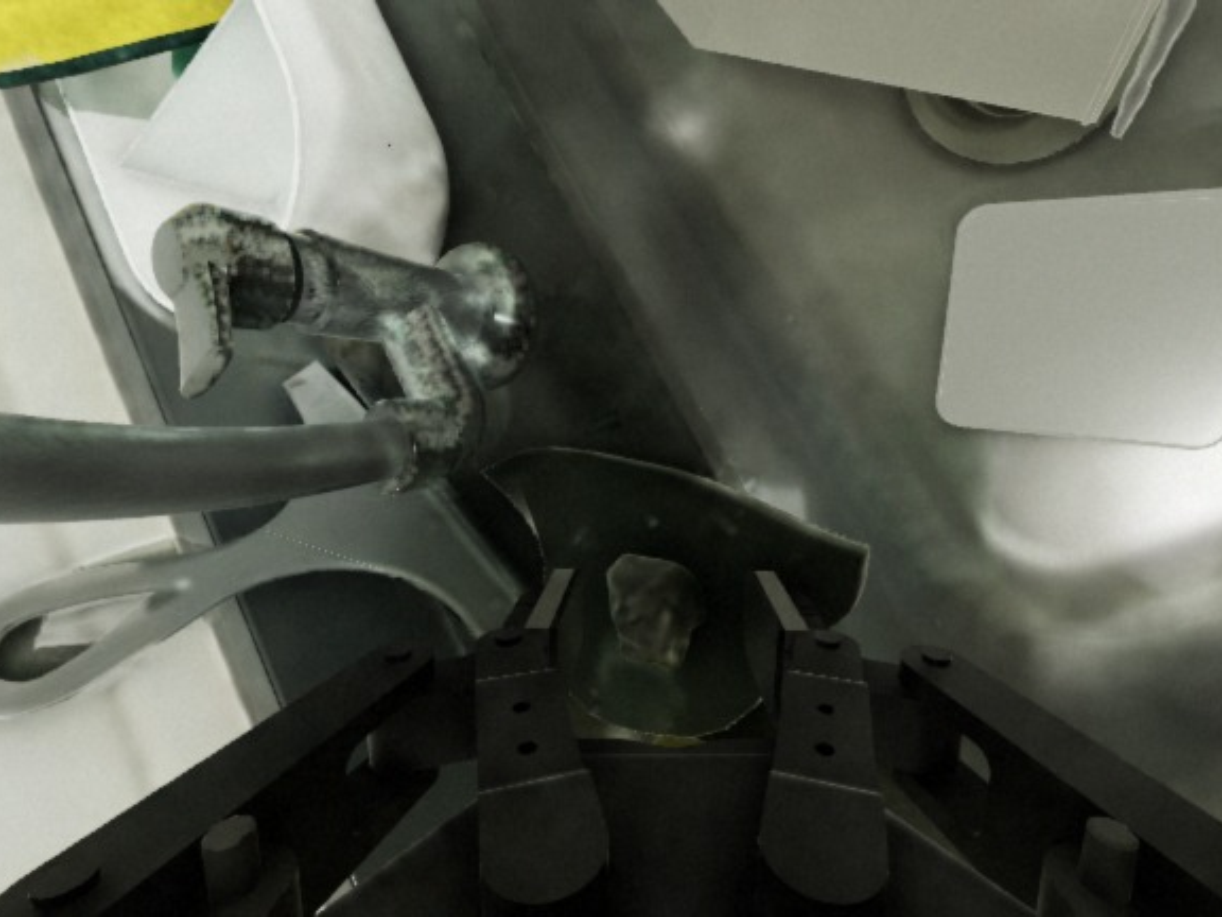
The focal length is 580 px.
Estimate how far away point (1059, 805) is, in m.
0.076
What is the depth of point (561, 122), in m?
0.235
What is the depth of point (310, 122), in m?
0.167
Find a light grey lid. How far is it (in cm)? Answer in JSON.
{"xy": [1146, 330], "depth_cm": 23.6}
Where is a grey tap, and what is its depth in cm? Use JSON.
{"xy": [491, 313], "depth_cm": 19.9}
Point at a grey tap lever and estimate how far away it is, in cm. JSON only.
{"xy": [221, 270], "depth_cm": 12.9}
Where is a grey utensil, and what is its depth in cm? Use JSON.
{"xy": [425, 521], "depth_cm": 21.6}
